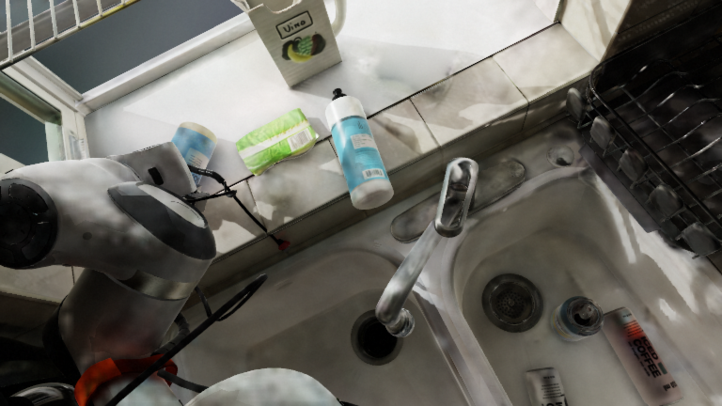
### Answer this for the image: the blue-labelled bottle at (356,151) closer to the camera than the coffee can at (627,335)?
yes

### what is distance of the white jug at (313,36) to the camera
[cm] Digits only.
67.5

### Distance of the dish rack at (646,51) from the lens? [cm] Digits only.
64.3

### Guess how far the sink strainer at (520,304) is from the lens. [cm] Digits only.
83.2

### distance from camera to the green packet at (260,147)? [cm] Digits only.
69.3

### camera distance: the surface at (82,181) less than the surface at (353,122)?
yes

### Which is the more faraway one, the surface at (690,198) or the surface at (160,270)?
surface at (690,198)

